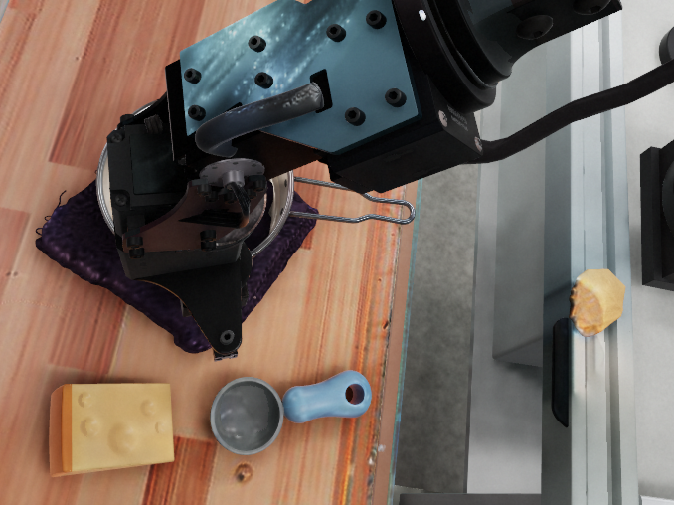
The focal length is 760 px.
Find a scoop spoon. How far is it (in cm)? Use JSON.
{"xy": [246, 429], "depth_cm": 38.3}
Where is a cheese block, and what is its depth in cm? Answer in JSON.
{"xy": [79, 412], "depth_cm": 34.6}
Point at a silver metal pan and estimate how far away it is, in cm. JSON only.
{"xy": [284, 182], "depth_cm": 40.2}
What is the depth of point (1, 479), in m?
0.357
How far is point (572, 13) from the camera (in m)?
0.180
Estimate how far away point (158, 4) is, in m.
0.468
